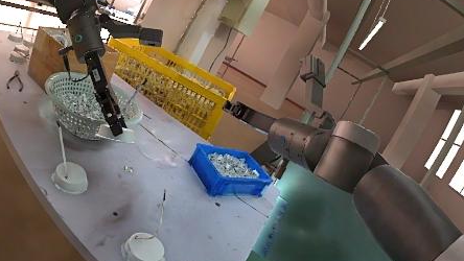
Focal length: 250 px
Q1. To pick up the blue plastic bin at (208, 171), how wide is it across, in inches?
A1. 8.6 inches

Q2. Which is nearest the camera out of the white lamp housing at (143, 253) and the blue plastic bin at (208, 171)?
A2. the white lamp housing

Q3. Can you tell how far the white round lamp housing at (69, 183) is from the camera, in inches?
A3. 14.3 inches

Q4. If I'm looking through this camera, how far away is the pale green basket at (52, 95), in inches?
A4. 17.0 inches

